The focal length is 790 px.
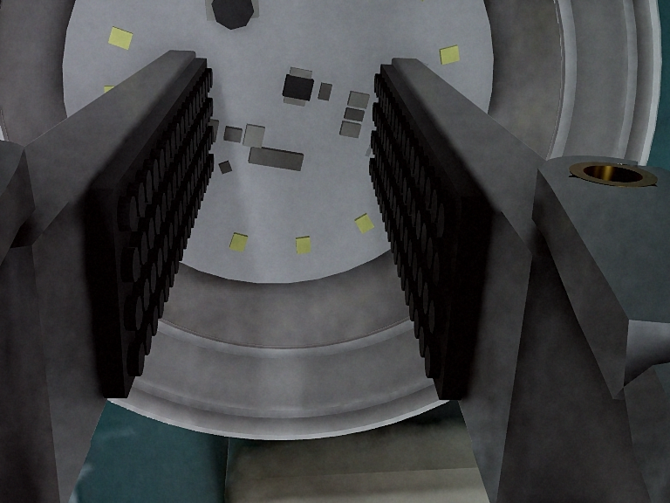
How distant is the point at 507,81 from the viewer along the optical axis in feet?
0.490

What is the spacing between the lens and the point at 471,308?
0.070 m

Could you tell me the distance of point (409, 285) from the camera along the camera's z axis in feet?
0.292

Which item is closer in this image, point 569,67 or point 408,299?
point 408,299

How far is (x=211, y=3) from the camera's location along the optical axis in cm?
13.4

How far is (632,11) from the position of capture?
12.4cm

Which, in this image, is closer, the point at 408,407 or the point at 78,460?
the point at 78,460

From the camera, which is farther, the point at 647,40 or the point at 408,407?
the point at 408,407

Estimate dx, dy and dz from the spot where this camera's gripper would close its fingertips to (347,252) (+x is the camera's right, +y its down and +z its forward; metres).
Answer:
(0.010, 0.022, 0.027)

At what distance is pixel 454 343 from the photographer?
7.2cm

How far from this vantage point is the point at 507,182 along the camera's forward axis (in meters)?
0.069

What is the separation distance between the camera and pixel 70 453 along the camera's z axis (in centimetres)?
6.1

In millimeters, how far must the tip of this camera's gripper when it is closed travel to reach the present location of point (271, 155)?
14

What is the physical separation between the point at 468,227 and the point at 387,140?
0.047 meters

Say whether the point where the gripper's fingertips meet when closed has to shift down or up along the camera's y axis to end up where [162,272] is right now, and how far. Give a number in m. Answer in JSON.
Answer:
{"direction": "down", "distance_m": 0.024}

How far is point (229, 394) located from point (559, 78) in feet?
0.274

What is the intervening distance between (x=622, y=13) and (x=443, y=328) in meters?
0.077

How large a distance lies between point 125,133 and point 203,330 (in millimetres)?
81

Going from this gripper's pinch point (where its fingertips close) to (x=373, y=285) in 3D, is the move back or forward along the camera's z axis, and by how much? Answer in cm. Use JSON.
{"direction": "forward", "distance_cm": 2.7}

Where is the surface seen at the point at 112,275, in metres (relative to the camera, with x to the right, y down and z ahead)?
(-0.019, 0.002, 0.067)

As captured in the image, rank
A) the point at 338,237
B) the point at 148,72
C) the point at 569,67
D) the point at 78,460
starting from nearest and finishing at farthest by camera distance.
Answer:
the point at 78,460
the point at 148,72
the point at 569,67
the point at 338,237

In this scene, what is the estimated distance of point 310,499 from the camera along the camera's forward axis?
0.240 meters

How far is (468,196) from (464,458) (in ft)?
0.625

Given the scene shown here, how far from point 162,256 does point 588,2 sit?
8.6 cm

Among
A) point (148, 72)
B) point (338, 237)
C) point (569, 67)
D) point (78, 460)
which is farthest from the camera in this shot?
point (338, 237)

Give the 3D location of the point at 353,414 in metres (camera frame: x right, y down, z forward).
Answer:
(0.004, 0.030, 0.148)

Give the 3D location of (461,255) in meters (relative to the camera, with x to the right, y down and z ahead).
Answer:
(0.011, 0.000, 0.068)
